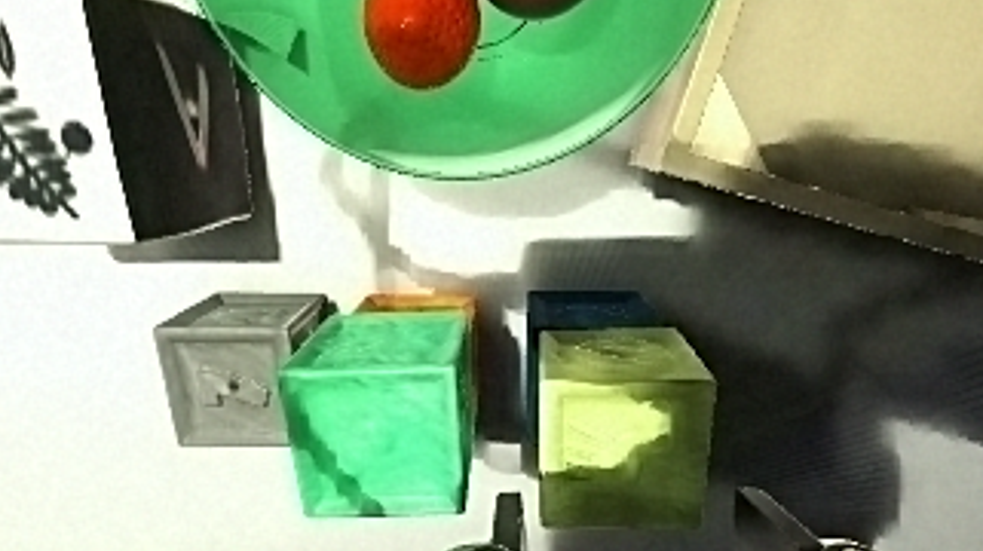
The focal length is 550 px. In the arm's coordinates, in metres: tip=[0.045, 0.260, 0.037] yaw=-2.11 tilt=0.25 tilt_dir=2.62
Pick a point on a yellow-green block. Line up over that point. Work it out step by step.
Yellow-green block: pixel (641, 402)
Spot straight below the gripper: (612, 482)
Gap right in the image ≈ 0.009 m
Gap up in the image ≈ 0.028 m
Image right, in the arm's axes = (cos(yaw), sin(yaw)) = (cos(-2.11), sin(-2.11)) = (-0.513, -0.858)
Image up, in the arm's axes = (-sin(yaw), cos(yaw)) = (0.858, -0.513)
Move = gap right · image right + gap up · image up = 0.009 · (-0.513, -0.858) + 0.028 · (0.858, -0.513) = (0.019, -0.022) m
Target = tip + move = (0.045, 0.260) + (0.019, -0.022) = (0.064, 0.238) m
Length of the move = √(0.019² + (-0.022)²) = 0.029 m
Lined up before the move (within 0.02 m)? 0.029 ≥ 0.02, so no
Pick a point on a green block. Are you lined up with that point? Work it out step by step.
Green block: pixel (402, 439)
Spot straight below the gripper: (612, 482)
Gap right in the image ≈ -0.066 m
Gap up in the image ≈ 0.017 m
Image right, in the arm's axes = (cos(yaw), sin(yaw)) = (cos(-2.11), sin(-2.11)) = (-0.513, -0.858)
Image up, in the arm's axes = (-sin(yaw), cos(yaw)) = (0.858, -0.513)
Move = gap right · image right + gap up · image up = -0.066 · (-0.513, -0.858) + 0.017 · (0.858, -0.513) = (0.048, 0.048) m
Target = tip + move = (0.045, 0.260) + (0.048, 0.048) = (0.093, 0.308) m
Length of the move = √(0.048² + 0.048²) = 0.068 m
Lined up (within 0.02 m)? 0.068 ≥ 0.02, so no
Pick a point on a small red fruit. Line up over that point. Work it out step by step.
Small red fruit: pixel (442, 32)
Spot straight below the gripper: (612, 482)
Gap right in the image ≈ -0.052 m
Gap up in the image ≈ 0.140 m
Image right, in the arm's axes = (cos(yaw), sin(yaw)) = (cos(-2.11), sin(-2.11)) = (-0.513, -0.858)
Image up, in the arm's axes = (-sin(yaw), cos(yaw)) = (0.858, -0.513)
Move = gap right · image right + gap up · image up = -0.052 · (-0.513, -0.858) + 0.140 · (0.858, -0.513) = (0.147, -0.027) m
Target = tip + move = (0.045, 0.260) + (0.147, -0.027) = (0.192, 0.233) m
Length of the move = √(0.147² + (-0.027)²) = 0.149 m
Lined up before the move (within 0.02 m)? 0.149 ≥ 0.02, so no
